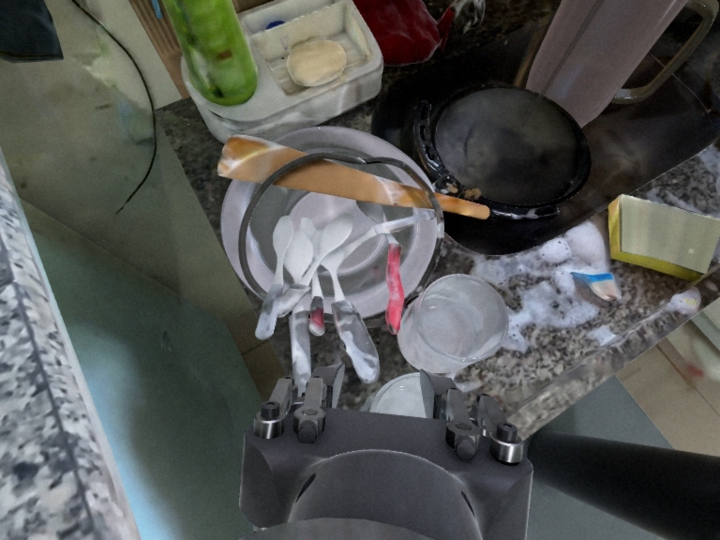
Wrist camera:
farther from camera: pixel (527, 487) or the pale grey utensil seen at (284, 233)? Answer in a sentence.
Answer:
Looking at pixel (527, 487) and the pale grey utensil seen at (284, 233), the one further back is the pale grey utensil seen at (284, 233).
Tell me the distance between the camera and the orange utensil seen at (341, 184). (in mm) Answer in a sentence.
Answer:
The distance from the camera to the orange utensil seen at (341, 184) comes out to 383 mm.
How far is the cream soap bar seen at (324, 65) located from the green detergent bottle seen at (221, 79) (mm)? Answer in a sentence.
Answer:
The vector from the cream soap bar seen at (324, 65) to the green detergent bottle seen at (221, 79) has a length of 119 mm.
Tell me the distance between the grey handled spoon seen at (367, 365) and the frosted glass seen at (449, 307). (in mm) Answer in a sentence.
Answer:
The distance separating the grey handled spoon seen at (367, 365) and the frosted glass seen at (449, 307) is roughly 97 mm.
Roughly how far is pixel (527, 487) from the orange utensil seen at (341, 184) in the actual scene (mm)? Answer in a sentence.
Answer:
The distance from pixel (527, 487) to the orange utensil seen at (341, 184) is 324 mm.
